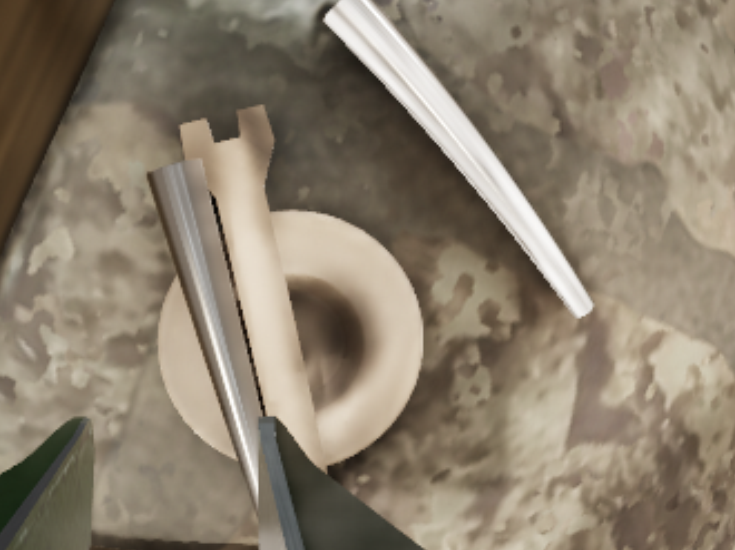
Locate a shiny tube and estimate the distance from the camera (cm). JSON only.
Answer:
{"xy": [228, 348], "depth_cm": 21.5}

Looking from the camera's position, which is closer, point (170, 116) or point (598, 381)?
point (170, 116)

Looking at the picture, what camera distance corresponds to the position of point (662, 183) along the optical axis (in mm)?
264

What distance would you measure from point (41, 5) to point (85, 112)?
6.3cm

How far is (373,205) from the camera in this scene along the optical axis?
0.803ft

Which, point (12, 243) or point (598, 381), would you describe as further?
point (598, 381)

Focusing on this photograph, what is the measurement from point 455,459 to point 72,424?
0.175 metres

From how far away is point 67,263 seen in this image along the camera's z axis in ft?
0.748

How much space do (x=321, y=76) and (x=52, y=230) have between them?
12.5 cm

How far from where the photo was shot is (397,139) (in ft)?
0.800

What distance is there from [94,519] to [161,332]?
9.6 cm

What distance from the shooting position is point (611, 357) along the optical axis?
26.7cm

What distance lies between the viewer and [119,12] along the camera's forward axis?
22.2 centimetres

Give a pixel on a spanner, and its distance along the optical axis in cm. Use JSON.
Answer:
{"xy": [263, 290], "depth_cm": 22.7}

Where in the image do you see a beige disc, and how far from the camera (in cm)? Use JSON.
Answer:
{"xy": [370, 306], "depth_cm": 23.6}

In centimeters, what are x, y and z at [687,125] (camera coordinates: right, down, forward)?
(15.3, -6.7, 26.4)

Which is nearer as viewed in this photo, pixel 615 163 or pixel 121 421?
pixel 121 421

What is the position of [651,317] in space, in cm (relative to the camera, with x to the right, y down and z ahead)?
(13.2, 1.9, 26.8)

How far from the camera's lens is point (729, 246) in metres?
0.272

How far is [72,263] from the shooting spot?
228mm
